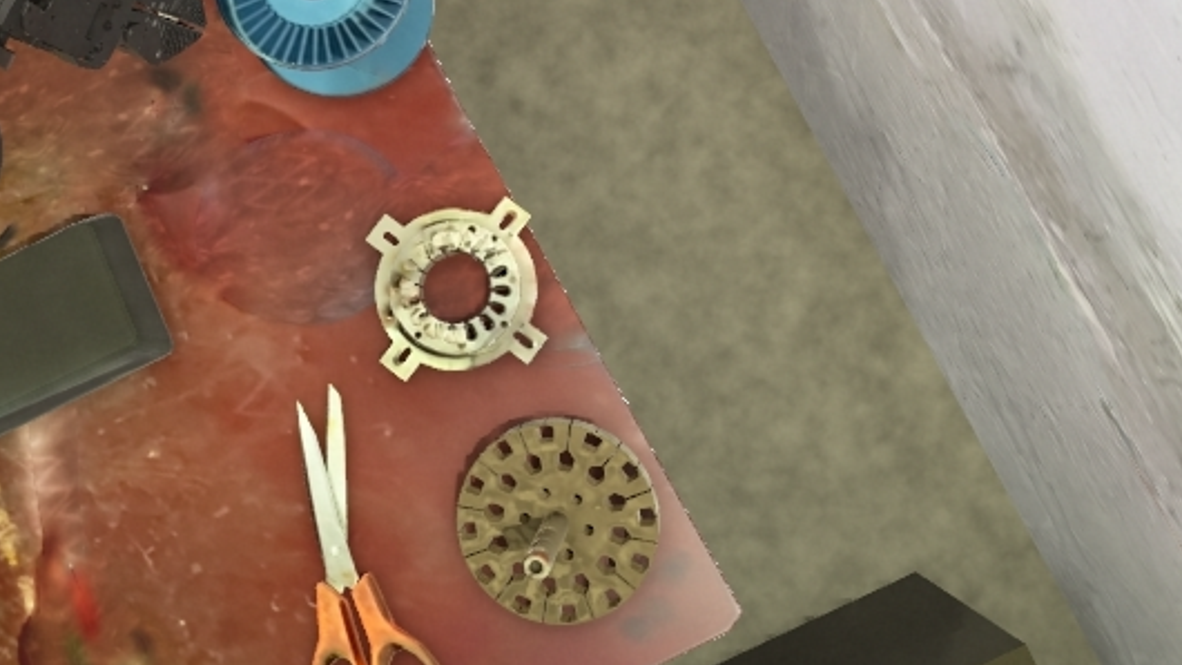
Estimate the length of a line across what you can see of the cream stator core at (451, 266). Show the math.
Physical span ≈ 11.1 cm
Edges: (443, 209), (466, 369)
Span in pixels = √((466 − 443)² + (369 − 209)²) = 162 px
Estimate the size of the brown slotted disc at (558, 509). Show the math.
Physical span ≈ 13.7 cm
Edges: (558, 417), (558, 624)
Span in pixels = 624 − 417 = 207 px
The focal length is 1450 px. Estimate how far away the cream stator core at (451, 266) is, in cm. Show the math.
Depth = focal length × physical span ÷ span in pixels = 1450 × 11.1 ÷ 162 = 99.4 cm
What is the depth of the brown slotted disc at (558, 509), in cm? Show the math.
Depth = focal length × physical span ÷ span in pixels = 1450 × 13.7 ÷ 207 = 96.0 cm
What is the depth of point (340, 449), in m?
0.997
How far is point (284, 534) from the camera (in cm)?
99.7
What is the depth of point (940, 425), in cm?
169.7
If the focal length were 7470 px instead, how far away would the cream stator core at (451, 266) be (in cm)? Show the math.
Depth = focal length × physical span ÷ span in pixels = 7470 × 11.1 ÷ 162 = 511.8 cm
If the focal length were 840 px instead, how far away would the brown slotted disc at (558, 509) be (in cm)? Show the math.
Depth = focal length × physical span ÷ span in pixels = 840 × 13.7 ÷ 207 = 55.6 cm
